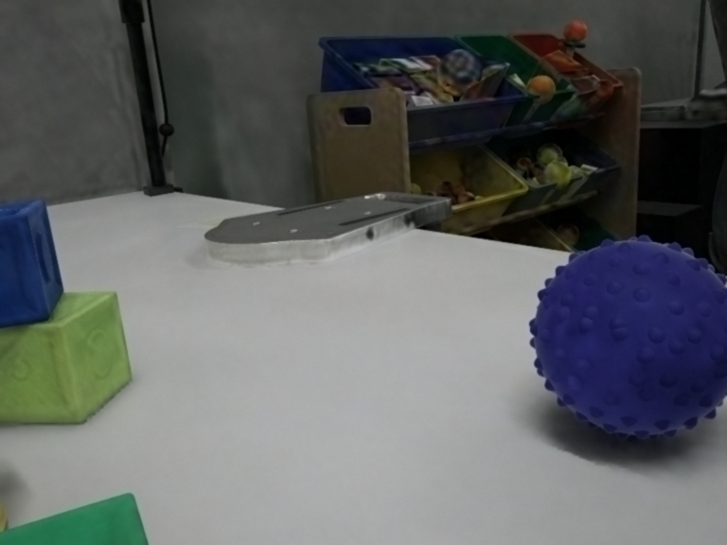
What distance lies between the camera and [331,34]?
1570 mm

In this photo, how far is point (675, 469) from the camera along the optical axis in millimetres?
260

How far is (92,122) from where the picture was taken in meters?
1.136

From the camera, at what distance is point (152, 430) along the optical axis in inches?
12.75

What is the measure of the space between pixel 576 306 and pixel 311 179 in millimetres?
1376

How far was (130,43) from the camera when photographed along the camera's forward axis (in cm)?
107.4

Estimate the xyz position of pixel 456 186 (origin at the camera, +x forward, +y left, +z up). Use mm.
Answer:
(1432, -202, 185)

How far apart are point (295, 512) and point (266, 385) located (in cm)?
11.8

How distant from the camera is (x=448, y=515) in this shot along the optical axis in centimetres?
24.3

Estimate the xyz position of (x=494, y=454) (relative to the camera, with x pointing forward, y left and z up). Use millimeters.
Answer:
(280, -55, -77)

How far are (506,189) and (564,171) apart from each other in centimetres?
14.9

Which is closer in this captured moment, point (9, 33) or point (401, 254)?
point (401, 254)

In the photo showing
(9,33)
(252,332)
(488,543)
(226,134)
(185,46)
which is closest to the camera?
(488,543)

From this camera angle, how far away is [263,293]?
530mm

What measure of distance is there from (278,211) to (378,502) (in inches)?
21.53

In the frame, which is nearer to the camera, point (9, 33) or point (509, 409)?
point (509, 409)

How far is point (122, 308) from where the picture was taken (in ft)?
1.705
